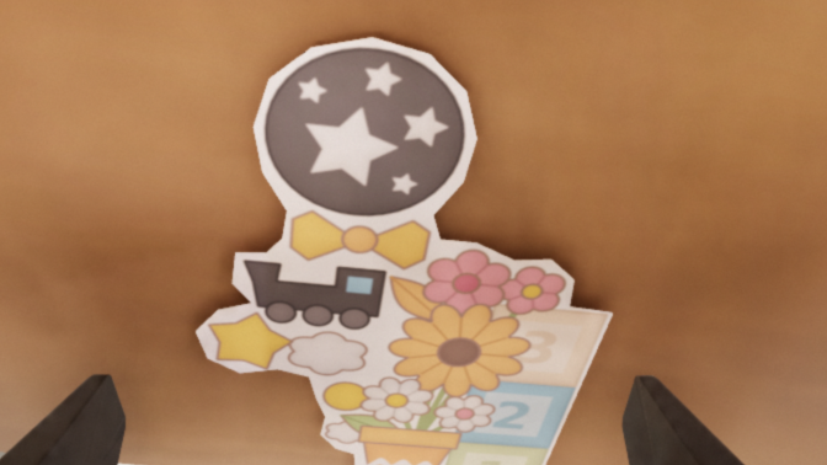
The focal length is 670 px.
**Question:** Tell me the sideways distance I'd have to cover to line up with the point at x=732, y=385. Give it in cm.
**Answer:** I need to move sideways to line up with the point at x=732, y=385, and the move is 7.1cm to the right.

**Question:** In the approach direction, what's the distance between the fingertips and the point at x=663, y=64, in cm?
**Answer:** Along the gripper's pointing direction, the point at x=663, y=64 lies ahead of the fingertips by 1.0cm.

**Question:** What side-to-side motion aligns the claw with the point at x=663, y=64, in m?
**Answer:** Lining my fingers up with the point at x=663, y=64 takes a sideways move of 0.041m to the right.

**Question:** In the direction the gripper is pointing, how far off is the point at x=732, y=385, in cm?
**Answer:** In the pointing direction, the distance still to close between the jaws and the point at x=732, y=385 is 1.0cm.

